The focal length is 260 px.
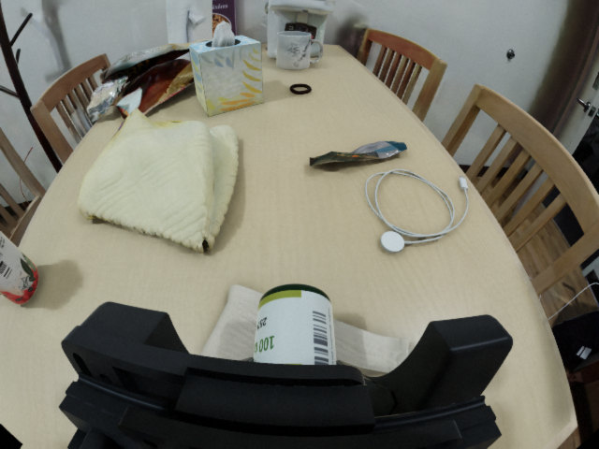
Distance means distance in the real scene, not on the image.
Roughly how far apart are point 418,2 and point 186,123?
112.9cm

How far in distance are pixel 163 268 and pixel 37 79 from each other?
1411mm

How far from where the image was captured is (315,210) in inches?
12.21

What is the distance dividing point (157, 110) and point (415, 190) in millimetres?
529

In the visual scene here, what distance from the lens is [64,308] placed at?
20.3 cm

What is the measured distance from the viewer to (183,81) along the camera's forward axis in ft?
1.61

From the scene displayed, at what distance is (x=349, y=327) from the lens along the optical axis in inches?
8.15

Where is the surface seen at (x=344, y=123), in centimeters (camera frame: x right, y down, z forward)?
(8.2, -18.2, 44.9)

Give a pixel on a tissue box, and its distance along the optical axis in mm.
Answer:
(234, 76), 417 mm

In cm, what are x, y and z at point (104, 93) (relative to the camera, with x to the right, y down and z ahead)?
(-43.8, -29.5, 42.6)

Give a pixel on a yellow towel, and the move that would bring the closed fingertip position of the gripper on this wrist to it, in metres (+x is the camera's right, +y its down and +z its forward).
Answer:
(139, 193), offset (-0.182, -0.122, 0.123)

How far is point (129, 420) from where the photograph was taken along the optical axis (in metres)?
0.02

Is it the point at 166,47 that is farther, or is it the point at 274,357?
the point at 166,47

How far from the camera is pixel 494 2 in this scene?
68.8cm

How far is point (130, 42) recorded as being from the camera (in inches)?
29.13

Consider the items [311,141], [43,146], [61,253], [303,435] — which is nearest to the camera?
[303,435]

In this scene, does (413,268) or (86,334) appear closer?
(86,334)

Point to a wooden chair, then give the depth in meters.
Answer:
(577, 184), 0.275 meters

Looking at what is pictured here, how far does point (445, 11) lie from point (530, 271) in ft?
4.86

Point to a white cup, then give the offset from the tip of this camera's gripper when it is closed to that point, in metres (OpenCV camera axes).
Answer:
(295, 42), offset (-0.007, -0.555, 0.424)

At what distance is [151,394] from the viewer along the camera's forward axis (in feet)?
0.13
